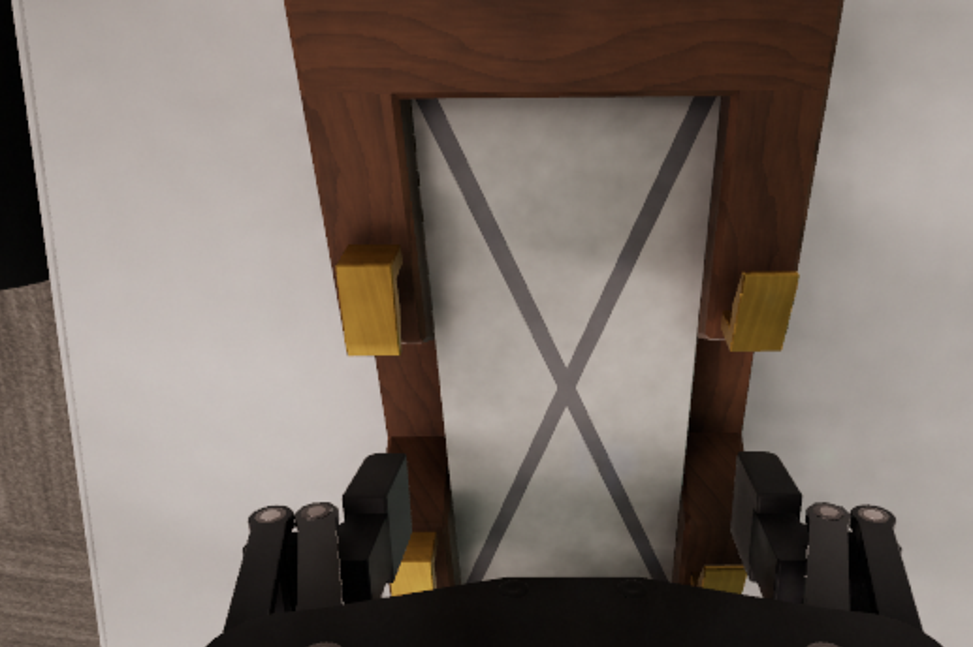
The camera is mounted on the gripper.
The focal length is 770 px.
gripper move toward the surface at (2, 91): Left 0.27 m, up 0.08 m and forward 0.26 m.
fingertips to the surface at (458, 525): 0.05 m.
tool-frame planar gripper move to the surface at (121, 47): Left 0.12 m and up 0.09 m.
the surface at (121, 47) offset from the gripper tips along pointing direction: 0.08 m.
